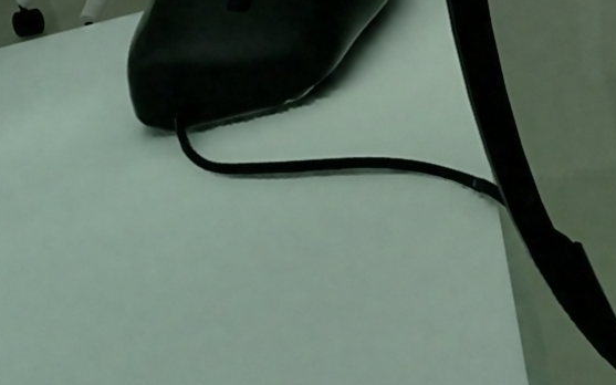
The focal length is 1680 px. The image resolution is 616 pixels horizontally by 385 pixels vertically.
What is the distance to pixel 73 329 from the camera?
1.200 ft

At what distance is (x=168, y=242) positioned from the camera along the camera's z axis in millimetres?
394

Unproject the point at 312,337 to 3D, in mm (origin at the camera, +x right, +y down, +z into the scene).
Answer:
(1, 28, 331)

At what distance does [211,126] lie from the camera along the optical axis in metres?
0.46

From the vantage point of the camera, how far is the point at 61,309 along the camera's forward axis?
377 millimetres

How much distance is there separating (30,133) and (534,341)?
0.21 meters

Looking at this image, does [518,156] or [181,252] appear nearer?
[518,156]

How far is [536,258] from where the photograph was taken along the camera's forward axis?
8.70 inches

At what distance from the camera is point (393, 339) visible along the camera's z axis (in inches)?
12.64

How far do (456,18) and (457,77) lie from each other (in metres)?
0.25

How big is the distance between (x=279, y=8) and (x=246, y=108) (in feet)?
0.10

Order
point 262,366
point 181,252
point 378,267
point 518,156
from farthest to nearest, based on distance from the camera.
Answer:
point 181,252 → point 378,267 → point 262,366 → point 518,156

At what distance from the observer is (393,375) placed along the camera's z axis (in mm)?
309

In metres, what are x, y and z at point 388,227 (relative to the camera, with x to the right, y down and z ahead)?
(0.018, 0.008, 0.367)

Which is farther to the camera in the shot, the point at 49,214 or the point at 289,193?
the point at 49,214

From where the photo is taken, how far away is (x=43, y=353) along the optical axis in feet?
1.18

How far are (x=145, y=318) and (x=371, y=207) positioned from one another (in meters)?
0.06
